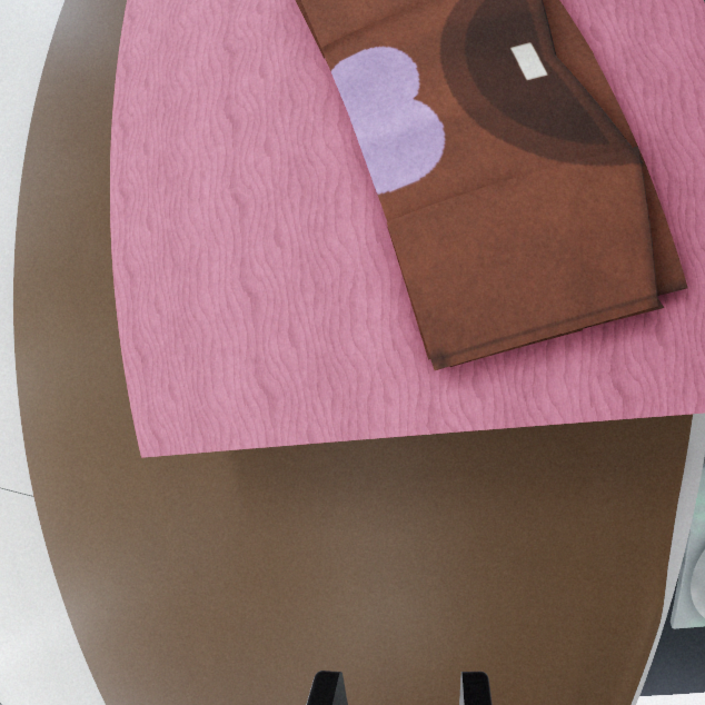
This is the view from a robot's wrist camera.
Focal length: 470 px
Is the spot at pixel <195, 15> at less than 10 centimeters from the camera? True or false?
false

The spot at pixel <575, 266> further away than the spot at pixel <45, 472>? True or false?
false

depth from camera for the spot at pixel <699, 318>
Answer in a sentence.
That's 21 centimeters.

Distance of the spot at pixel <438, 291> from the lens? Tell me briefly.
About 24 centimeters from the camera.

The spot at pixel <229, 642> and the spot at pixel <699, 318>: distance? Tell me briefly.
Around 56 centimeters, point to point.

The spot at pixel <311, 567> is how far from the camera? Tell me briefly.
Maybe 42 centimeters.

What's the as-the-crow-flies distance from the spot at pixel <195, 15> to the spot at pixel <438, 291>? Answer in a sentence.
The distance is about 32 centimeters.

